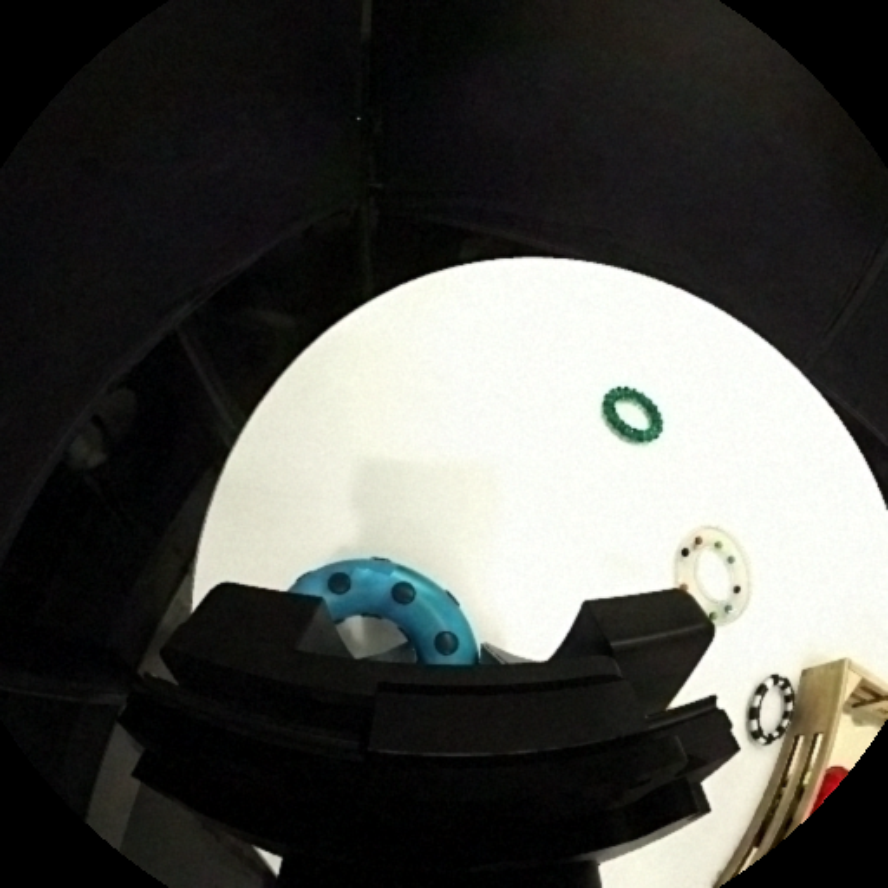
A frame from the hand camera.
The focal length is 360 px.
What is the full left/right, up/down, forward/back move of the jaws toward the dark green ring located at x=609, y=413? Give it in millimetres. Number only. Positive means right and down and forward.
144, -63, 187

In image terms, is the clear ring located at x=736, y=566 left of the end effector?
No.

In gripper-forward terms, how far away is the clear ring located at x=736, y=566 from the tips? Give it in millimetres. Number only.
62

